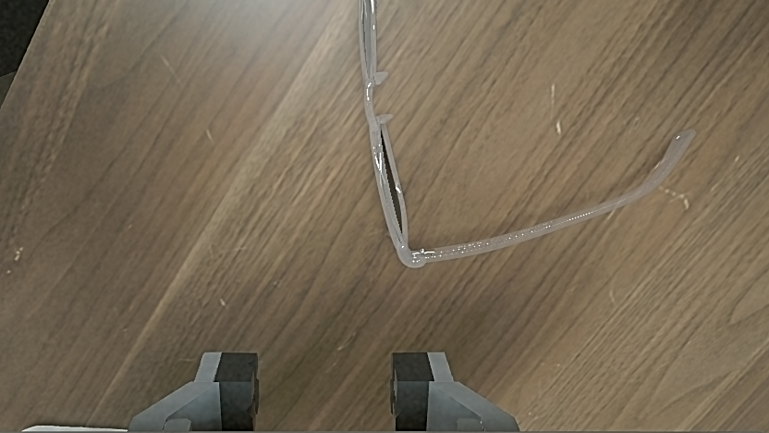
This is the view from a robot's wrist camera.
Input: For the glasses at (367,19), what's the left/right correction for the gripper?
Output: 1.6 cm right, approximately.
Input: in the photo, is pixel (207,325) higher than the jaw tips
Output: Yes.
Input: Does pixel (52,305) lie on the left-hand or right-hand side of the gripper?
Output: Hmm, left.
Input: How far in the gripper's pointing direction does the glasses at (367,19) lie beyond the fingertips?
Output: It's 9.8 cm.
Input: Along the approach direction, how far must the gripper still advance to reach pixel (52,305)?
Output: About 15.1 cm, forward only.
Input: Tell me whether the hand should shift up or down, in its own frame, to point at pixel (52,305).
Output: You'd move down.
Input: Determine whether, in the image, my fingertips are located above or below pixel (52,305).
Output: In the image, the fingertips are below pixel (52,305).
